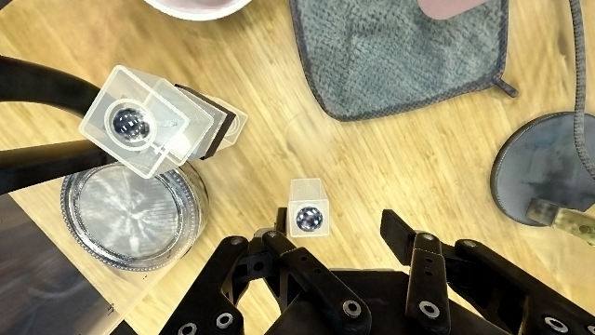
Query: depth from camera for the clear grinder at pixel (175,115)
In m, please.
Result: 0.110 meters
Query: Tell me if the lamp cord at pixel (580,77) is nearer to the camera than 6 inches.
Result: nope
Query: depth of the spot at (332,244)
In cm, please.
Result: 29.7 centimeters
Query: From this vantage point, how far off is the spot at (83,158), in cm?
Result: 15.7 centimeters
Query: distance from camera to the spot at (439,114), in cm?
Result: 25.8 centimeters
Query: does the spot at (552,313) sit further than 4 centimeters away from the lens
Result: yep
